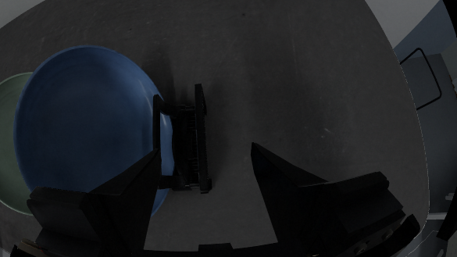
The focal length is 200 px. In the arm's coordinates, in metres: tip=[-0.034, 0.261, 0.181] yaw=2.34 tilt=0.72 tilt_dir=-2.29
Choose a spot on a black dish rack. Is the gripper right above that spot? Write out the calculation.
Black dish rack: at (188, 151)
Where the gripper would land: (212, 166)
Error right in the picture ~ -0.030 m
Error up in the picture ~ 0.019 m
Picture right, in the arm's axes = (cos(yaw), sin(yaw)) = (cos(2.34), sin(2.34)) = (-0.696, 0.718)
Picture up, in the arm's axes = (-sin(yaw), cos(yaw)) = (-0.718, -0.696)
Move = error right * picture right + error up * picture up = -0.030 * (-0.696, 0.718) + 0.019 * (-0.718, -0.696) = (0.007, -0.035) m
Goal = tip + move = (-0.034, 0.261) + (0.007, -0.035) = (-0.027, 0.226) m
Length of the move = sqrt(0.007**2 + (-0.035)**2) = 0.036 m
Lined up (within 0.02 m)? 0.036 >= 0.02, so no
